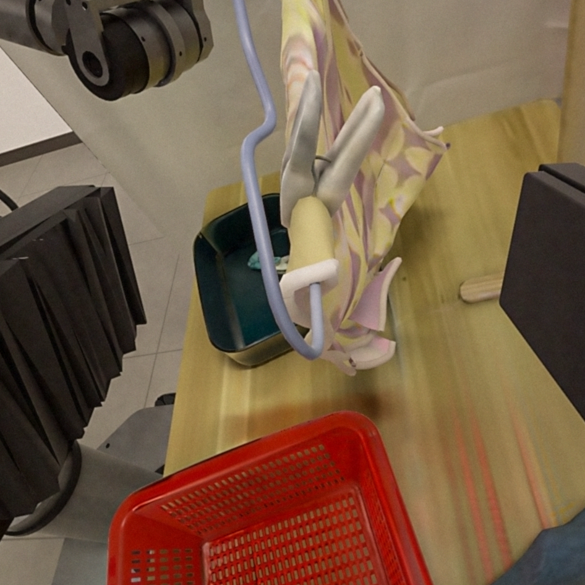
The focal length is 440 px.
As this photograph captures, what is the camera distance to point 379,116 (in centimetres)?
12.9

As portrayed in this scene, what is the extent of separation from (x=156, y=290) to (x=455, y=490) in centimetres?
161.2

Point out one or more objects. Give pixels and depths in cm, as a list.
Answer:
- red plastic basket (350, 444): 40.5 cm
- light grey clothespin (338, 164): 14.3 cm
- blue wire hanger (261, 226): 10.9 cm

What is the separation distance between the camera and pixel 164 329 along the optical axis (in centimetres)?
171.2

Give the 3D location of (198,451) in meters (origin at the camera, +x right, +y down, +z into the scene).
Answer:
(-0.115, 0.196, 0.544)

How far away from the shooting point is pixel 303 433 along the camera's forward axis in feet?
1.33

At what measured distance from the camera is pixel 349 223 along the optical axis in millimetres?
283

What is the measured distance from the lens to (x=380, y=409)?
0.49m

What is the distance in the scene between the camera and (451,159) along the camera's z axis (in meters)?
0.67

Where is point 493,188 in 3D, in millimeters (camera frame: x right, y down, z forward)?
(286, -147, 615)

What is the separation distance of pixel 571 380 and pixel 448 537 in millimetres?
419

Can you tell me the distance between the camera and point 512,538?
384 mm

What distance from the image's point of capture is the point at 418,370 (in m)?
0.50

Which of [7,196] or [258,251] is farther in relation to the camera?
[7,196]

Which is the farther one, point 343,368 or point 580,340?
point 343,368

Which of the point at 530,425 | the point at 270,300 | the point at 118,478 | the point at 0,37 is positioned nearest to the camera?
the point at 270,300

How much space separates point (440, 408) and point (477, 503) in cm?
10.0

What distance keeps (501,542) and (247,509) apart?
24.7cm
